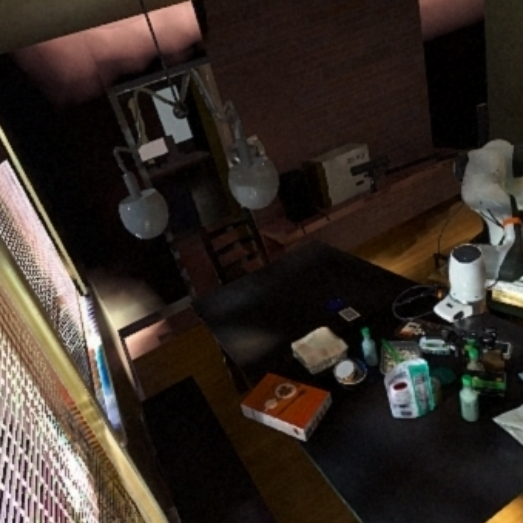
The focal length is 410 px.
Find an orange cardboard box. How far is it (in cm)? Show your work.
Pixel: (275, 406)
Endpoints: (275, 428), (295, 381)
Span in pixels = sqrt((295 - 275)**2 + (428 - 381)**2) = 51 px
True span ~ 20.2 cm
Depth = focal length * true span / span in pixels = 410 * 20.2 / 51 = 162.4 cm
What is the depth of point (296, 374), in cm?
171.8
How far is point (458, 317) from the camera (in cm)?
111.7
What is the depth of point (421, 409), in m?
1.357
